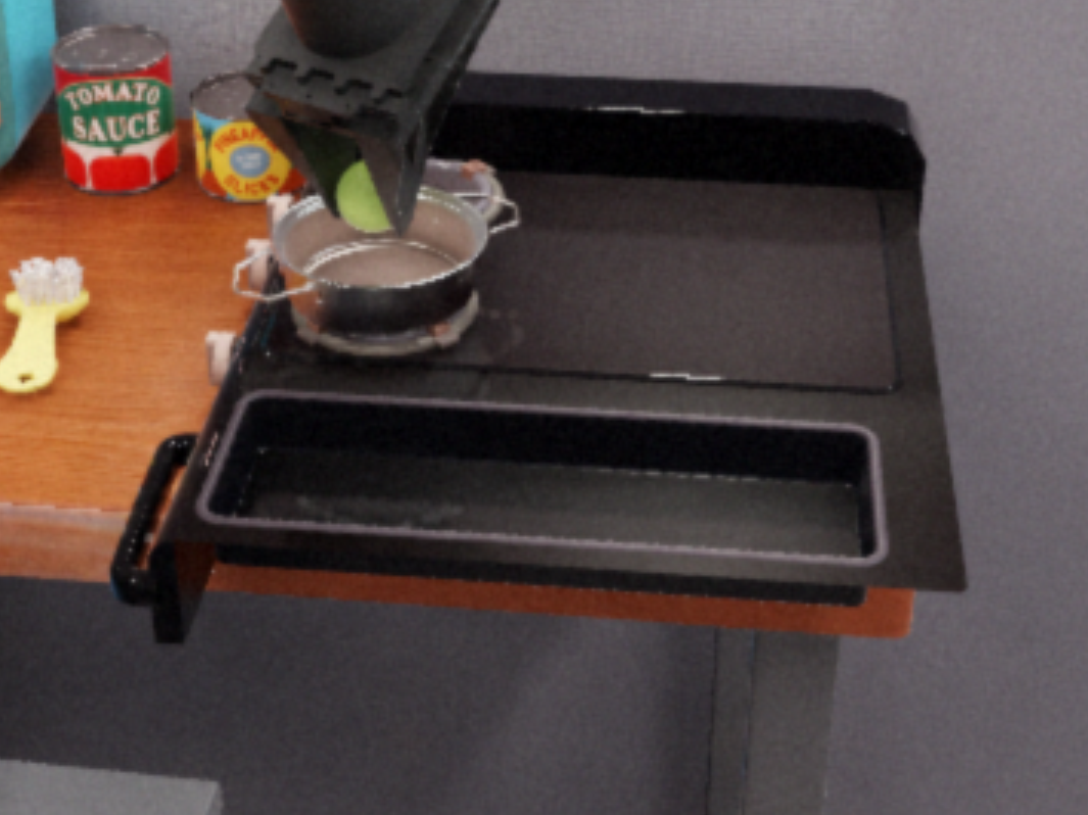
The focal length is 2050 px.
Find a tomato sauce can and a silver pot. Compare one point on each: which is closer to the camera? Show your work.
Tomato sauce can: at (142, 133), depth ≈ 117.5 cm
Silver pot: at (409, 289), depth ≈ 92.0 cm
Comparison: 92.0 < 117.5
Closer: silver pot
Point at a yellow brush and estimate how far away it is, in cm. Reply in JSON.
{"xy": [44, 295], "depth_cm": 106.1}
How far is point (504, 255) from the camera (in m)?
1.015
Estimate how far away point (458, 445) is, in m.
0.908
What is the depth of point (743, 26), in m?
1.212
